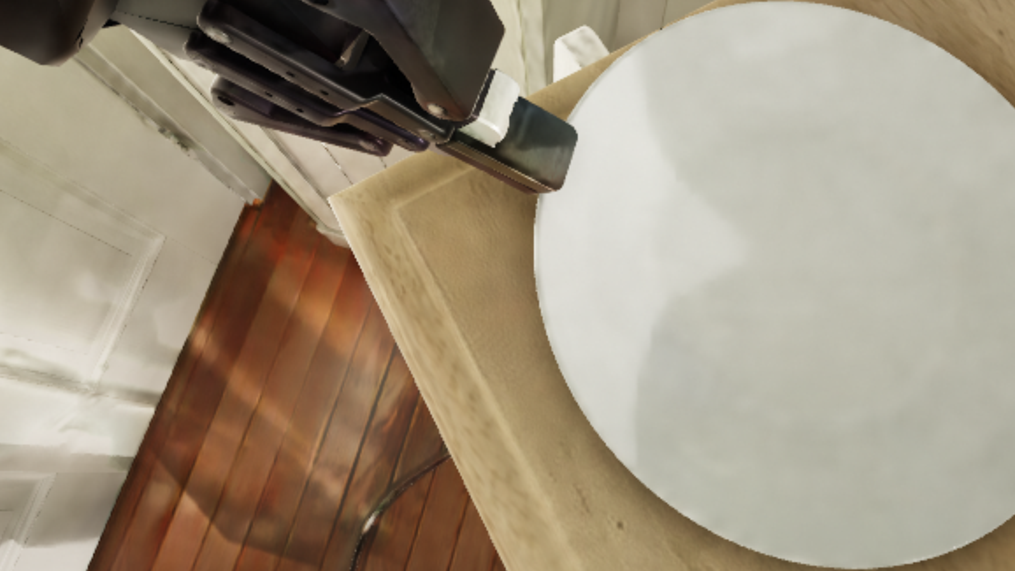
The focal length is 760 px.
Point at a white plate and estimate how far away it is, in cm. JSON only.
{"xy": [910, 331], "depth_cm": 23.6}
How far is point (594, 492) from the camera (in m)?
0.228
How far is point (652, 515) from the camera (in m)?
0.225
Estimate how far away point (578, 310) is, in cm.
22.2
